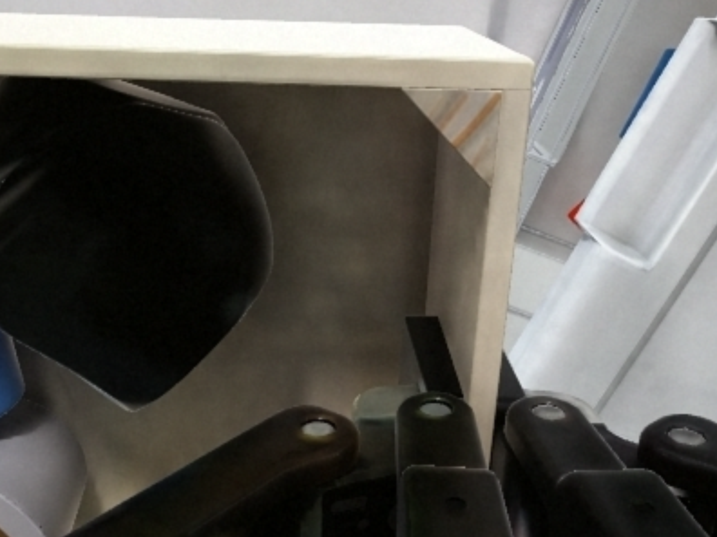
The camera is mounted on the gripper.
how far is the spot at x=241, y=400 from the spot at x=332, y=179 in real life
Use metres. 0.056
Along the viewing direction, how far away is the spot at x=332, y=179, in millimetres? 175
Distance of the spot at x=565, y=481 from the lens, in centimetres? 10.4
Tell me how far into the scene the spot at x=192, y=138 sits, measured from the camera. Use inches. 5.4
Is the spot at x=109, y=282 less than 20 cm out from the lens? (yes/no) yes
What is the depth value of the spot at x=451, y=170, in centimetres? 15.4
